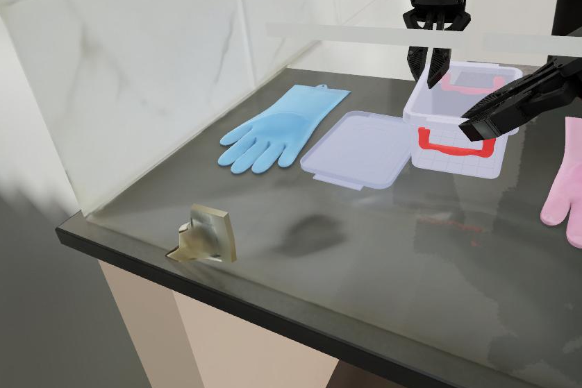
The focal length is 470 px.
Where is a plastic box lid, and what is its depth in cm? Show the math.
Position in the image: (356, 151)
Edge pixels: (316, 143), (408, 158)
Apparent span = √((408 − 316)² + (158 − 143)²) = 93 px
Physical span ≈ 15.3 cm
Distance from the camera = focal length × physical span / apparent span = 470 × 15.3 / 93 = 77.3 cm
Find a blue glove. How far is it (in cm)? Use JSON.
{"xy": [289, 120], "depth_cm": 84.0}
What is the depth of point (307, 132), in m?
0.80
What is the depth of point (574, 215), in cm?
55.3
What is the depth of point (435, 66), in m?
0.71
